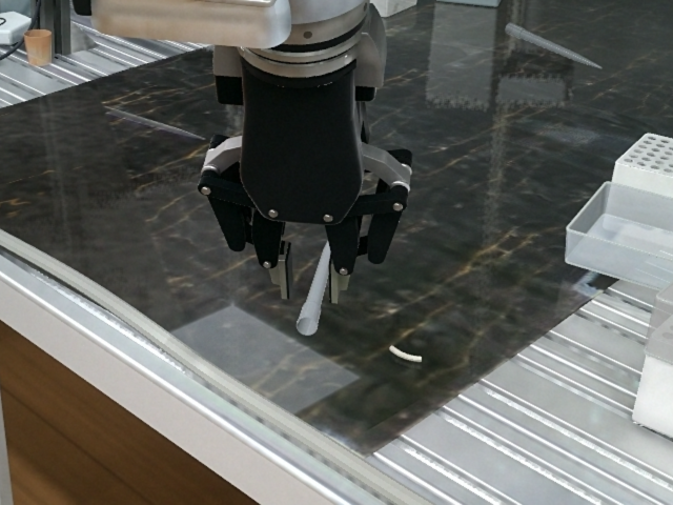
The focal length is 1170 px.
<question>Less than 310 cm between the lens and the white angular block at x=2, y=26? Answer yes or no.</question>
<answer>yes</answer>
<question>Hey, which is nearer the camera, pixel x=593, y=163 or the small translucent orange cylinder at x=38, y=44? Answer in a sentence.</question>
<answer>Comparing how far pixel x=593, y=163 and the small translucent orange cylinder at x=38, y=44 are from the camera, the nearer is pixel x=593, y=163.</answer>
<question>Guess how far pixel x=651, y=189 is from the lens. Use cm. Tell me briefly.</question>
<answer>Along the camera's viewing axis, pixel x=651, y=189 is 88.2 cm out.</answer>
